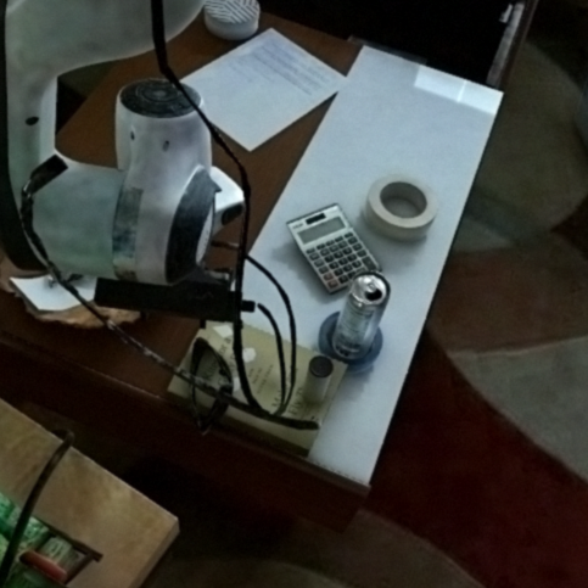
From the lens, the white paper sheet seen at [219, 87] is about 131.5 cm away.
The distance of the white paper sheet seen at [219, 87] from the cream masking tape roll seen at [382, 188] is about 38.7 cm.
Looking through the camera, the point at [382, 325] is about 105.6 cm away.
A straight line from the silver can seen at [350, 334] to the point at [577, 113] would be 135.6 cm long.
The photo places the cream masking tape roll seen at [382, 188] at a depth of 116.0 cm.
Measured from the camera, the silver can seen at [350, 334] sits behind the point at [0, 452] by 37.1 cm.
